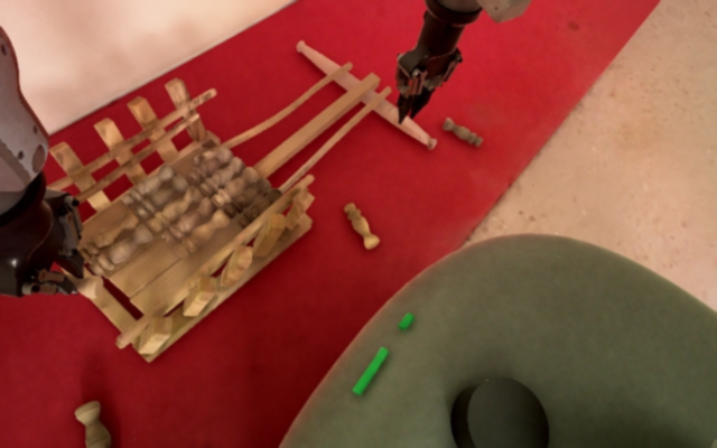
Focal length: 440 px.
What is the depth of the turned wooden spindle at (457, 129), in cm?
77.3
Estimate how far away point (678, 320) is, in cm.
40.4
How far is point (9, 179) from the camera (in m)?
0.237
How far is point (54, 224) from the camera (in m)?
0.360
